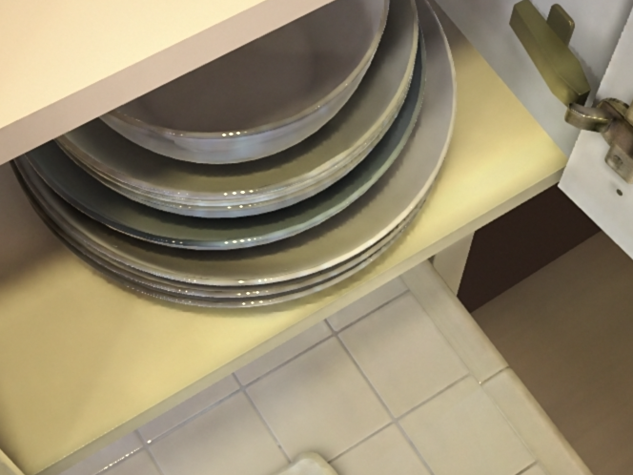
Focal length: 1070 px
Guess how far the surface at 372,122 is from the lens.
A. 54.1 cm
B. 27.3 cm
A
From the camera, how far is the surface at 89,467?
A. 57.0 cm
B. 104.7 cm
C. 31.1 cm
B
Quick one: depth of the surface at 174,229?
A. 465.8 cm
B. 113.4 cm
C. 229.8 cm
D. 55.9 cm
D
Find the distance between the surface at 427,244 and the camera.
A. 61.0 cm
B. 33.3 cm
A
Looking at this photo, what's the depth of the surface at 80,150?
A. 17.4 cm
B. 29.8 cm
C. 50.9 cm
C
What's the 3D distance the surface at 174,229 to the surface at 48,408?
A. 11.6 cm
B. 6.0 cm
A
